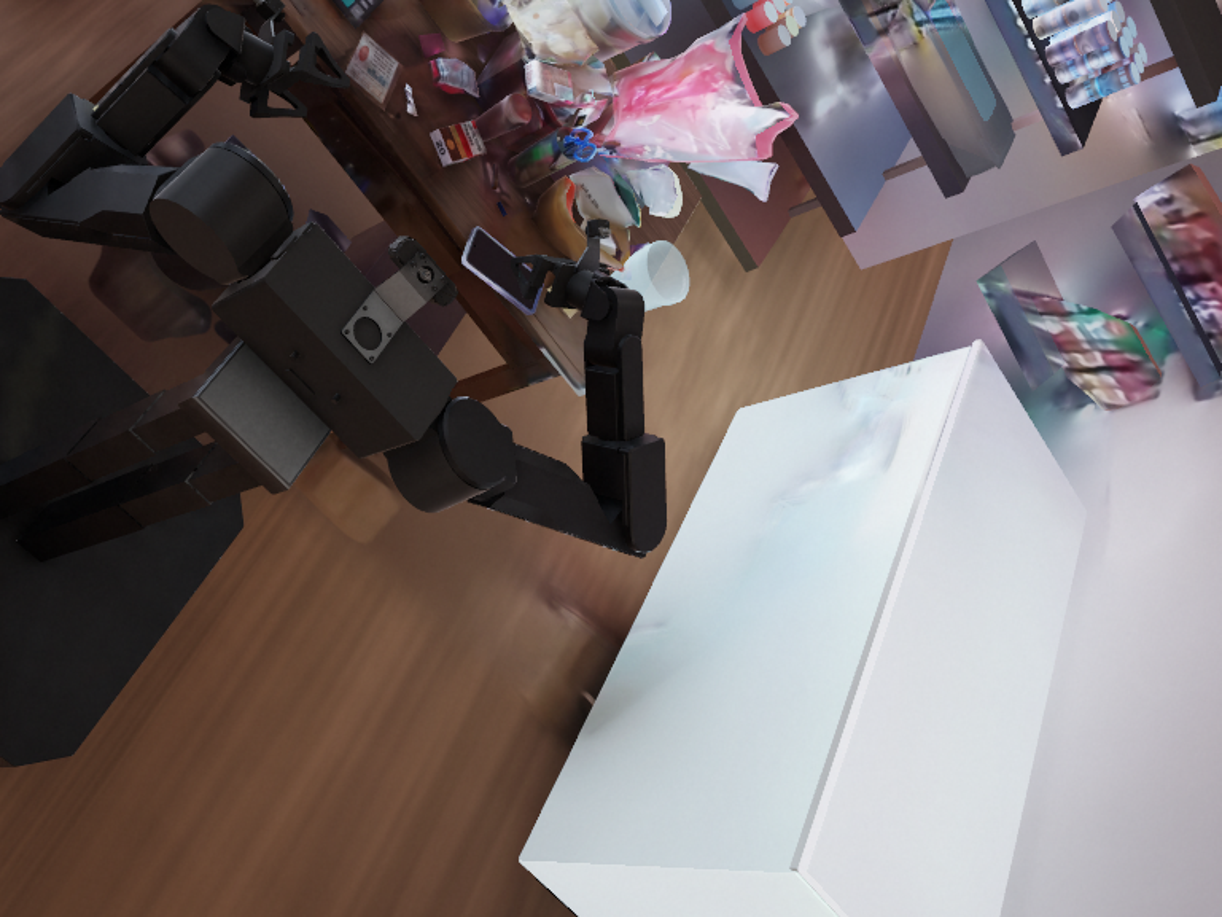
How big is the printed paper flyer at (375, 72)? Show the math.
Actual size ≈ 8.4 cm
Opposite edges: (353, 53), (394, 88)
Size in the image = √((394 - 353)² + (88 - 53)²) = 54 px
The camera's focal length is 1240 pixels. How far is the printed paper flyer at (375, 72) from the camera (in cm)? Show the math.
Depth = focal length × actual size / size in the image = 1240 × 8.4 / 54 = 192.9 cm
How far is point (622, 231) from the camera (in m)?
2.240
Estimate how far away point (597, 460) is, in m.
1.788
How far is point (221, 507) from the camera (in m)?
2.194
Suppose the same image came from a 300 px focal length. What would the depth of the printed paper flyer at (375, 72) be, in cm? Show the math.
Depth = focal length × actual size / size in the image = 300 × 8.4 / 54 = 46.7 cm
